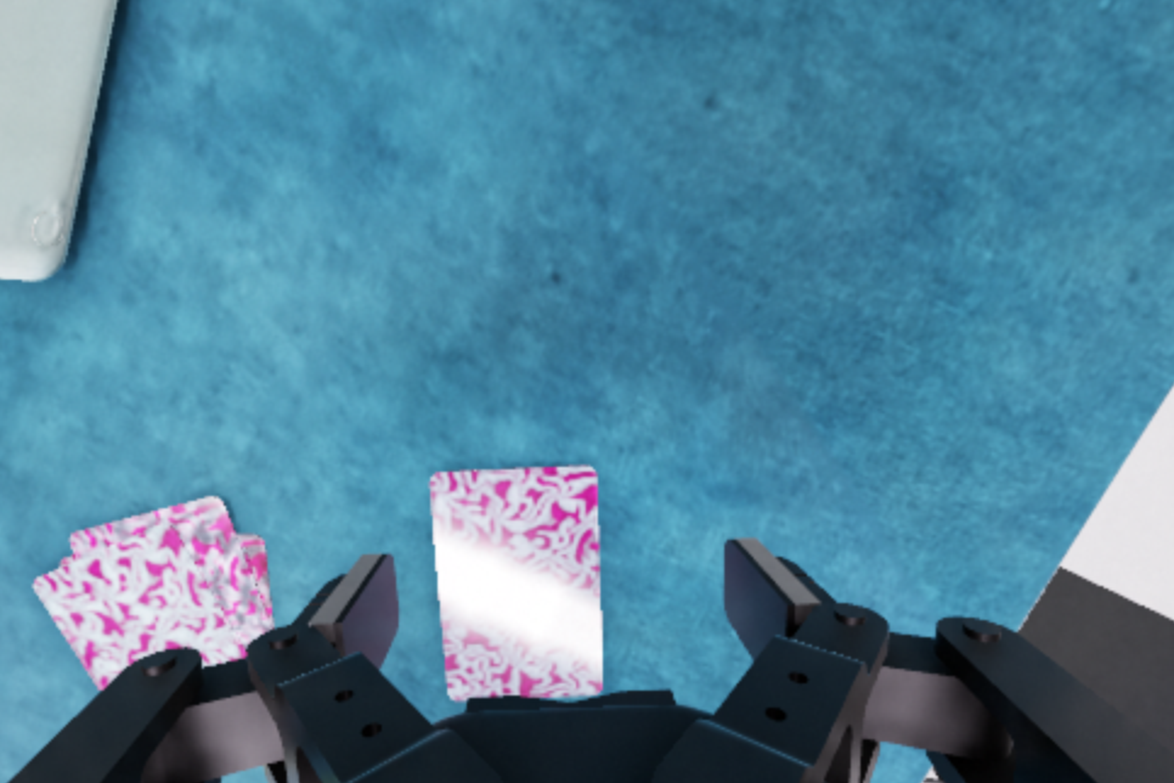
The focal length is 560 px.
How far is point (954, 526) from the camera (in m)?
0.197
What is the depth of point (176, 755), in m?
0.092
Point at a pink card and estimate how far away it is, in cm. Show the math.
Pixel: (538, 587)
Edges: (437, 585), (600, 580)
Size in pixels = sqrt((600 - 437)^2 + (585 - 580)^2) = 163 px
Real size ≈ 5.7 cm
Distance from the camera = focal length * real size / size in pixels = 560 * 5.7 / 163 = 19.6 cm
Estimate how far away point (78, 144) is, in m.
0.167
